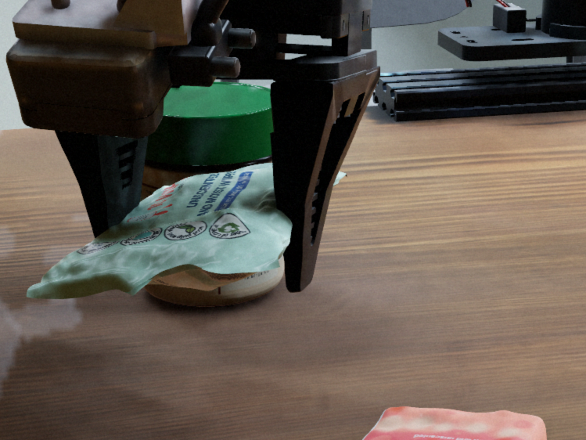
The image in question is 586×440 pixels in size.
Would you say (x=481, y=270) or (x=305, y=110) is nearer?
(x=305, y=110)

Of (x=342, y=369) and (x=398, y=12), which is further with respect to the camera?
(x=398, y=12)

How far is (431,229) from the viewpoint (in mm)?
652

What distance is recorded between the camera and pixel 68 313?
555mm

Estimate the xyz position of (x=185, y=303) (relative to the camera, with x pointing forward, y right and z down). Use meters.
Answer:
(0.555, -0.046, 0.036)

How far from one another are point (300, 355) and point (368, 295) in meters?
0.069

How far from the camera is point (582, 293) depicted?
0.569 m

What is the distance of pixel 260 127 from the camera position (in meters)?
0.537

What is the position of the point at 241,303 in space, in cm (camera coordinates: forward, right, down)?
(56.3, -2.2, 3.6)

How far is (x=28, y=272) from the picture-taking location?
0.601 m

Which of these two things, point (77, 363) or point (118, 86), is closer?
point (118, 86)

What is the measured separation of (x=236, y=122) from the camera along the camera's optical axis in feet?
1.738

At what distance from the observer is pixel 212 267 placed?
388mm

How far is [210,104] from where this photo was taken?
0.549m

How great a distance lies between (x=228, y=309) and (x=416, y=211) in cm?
15.9

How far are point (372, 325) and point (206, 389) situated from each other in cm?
8.7

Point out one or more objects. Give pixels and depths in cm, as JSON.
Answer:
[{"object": "wet wipes packet", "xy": [235, 206], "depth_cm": 44.2}]

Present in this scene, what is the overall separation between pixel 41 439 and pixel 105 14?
0.539 ft
